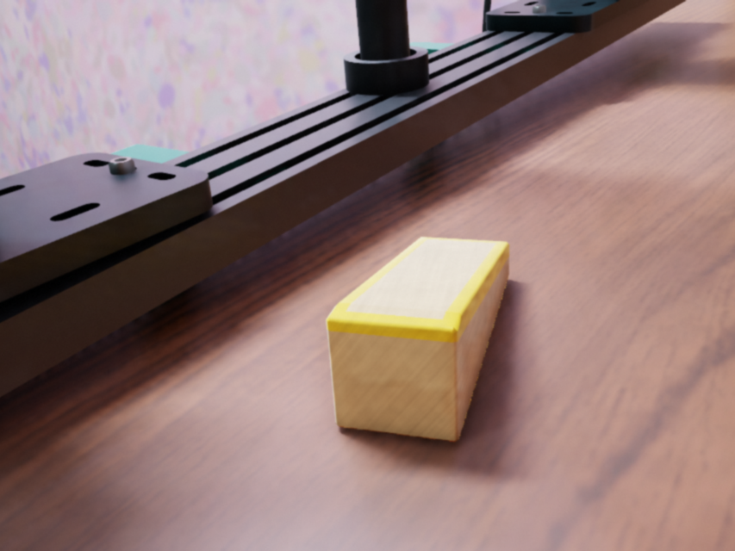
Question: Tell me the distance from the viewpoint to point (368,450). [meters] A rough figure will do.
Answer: 0.19

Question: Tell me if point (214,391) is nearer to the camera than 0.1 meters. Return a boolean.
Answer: False

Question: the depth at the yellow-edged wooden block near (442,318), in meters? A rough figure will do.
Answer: 0.18

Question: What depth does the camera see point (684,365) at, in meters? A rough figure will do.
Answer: 0.22

